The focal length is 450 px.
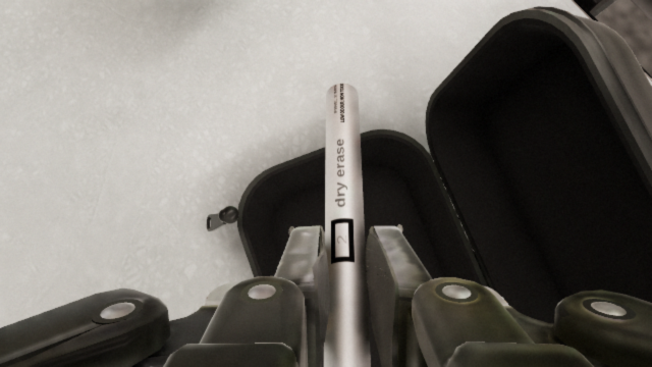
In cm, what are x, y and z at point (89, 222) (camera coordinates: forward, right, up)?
(25.8, -13.7, -2.3)

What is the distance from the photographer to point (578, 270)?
0.194m

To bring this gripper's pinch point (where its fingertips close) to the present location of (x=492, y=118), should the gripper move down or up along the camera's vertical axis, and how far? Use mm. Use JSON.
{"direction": "up", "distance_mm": 53}

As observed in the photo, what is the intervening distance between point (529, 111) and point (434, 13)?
0.114 metres

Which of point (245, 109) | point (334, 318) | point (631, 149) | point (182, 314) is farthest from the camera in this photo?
point (245, 109)

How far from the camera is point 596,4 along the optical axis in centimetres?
89.4

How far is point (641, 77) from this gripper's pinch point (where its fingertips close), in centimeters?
11.2

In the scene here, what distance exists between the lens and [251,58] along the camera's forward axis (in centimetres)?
27.4

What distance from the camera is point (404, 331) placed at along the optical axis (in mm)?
74

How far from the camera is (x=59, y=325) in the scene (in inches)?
2.18

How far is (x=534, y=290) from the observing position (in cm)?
21.1

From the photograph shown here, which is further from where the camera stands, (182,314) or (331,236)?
(182,314)

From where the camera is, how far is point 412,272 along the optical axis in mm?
79

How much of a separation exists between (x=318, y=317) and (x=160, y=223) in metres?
0.205

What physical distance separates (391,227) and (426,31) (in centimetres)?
20.1

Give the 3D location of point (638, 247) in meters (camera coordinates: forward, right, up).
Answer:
(0.163, 0.114, -0.023)

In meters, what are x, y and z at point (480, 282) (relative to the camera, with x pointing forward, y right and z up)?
(0.218, 0.075, -0.048)

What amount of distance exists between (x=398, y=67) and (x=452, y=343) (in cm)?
23.9

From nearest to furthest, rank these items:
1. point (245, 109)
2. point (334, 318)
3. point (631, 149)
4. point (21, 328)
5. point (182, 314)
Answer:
point (21, 328)
point (334, 318)
point (631, 149)
point (182, 314)
point (245, 109)

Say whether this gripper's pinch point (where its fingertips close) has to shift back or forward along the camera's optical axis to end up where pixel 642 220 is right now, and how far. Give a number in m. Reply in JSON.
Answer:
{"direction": "forward", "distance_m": 0.048}

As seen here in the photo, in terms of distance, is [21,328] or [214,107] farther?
[214,107]

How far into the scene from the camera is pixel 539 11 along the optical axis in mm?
142

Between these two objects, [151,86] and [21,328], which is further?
[151,86]

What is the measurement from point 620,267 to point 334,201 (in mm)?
130

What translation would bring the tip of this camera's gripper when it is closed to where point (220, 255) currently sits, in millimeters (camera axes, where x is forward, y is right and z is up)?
(142, -64, -19)

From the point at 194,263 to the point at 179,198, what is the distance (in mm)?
39

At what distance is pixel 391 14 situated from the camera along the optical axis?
277 millimetres
